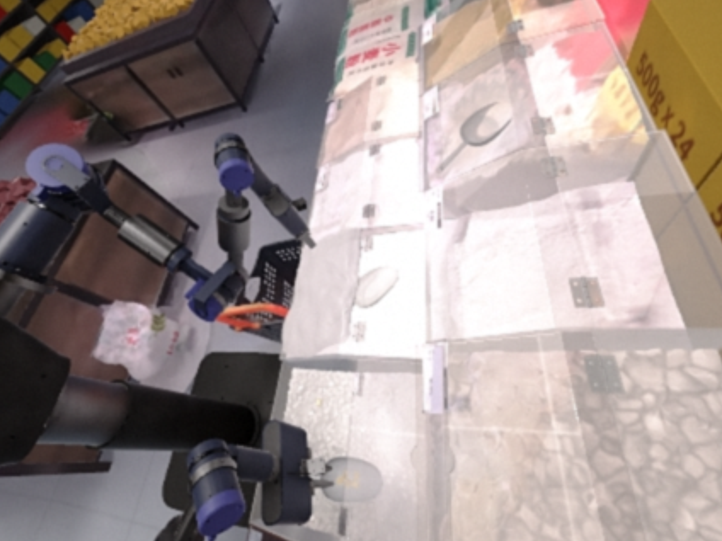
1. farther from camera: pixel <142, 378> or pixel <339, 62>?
Pixel <142, 378>, it's more distant.
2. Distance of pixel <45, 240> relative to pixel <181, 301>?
Somewhere around 5.7 feet.
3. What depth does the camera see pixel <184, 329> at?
Somewhere near 6.8 feet.
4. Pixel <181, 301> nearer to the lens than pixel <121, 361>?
No.
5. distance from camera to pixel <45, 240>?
I'd estimate 2.0 feet.
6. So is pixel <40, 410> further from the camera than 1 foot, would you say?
Yes.
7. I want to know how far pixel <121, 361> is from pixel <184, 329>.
roughly 1.3 feet
